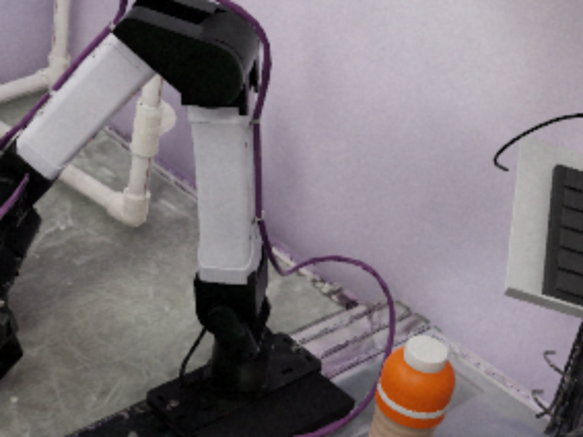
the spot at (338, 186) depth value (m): 1.54
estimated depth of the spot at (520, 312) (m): 1.39
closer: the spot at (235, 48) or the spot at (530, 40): spot at (235, 48)
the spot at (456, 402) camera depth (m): 1.36
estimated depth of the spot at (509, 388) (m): 1.41
